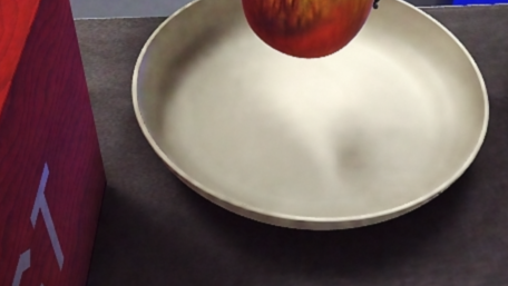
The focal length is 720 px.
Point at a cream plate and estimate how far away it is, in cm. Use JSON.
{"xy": [421, 112], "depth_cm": 42.5}
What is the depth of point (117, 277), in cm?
33.6
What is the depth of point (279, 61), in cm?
44.7
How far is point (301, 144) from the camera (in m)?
0.400
